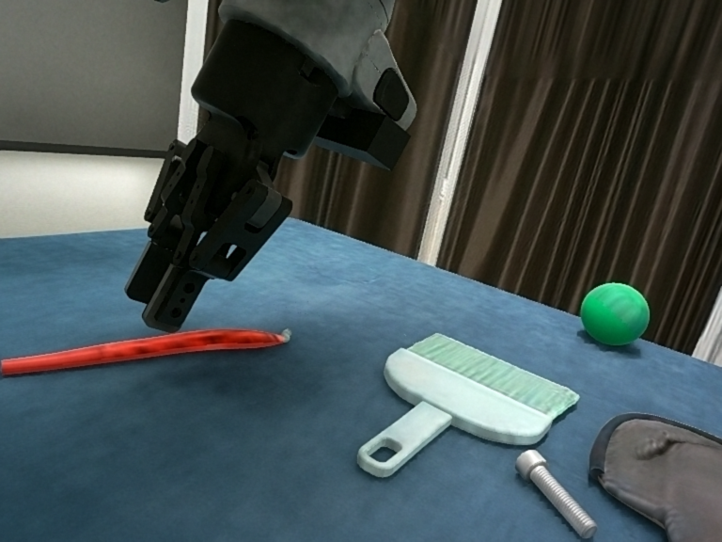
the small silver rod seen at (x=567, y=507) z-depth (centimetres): 25.9
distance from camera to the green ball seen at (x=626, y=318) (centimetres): 50.0
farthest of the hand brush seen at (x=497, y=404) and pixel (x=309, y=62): hand brush seen at (x=497, y=404)
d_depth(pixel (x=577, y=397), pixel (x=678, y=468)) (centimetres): 9.4
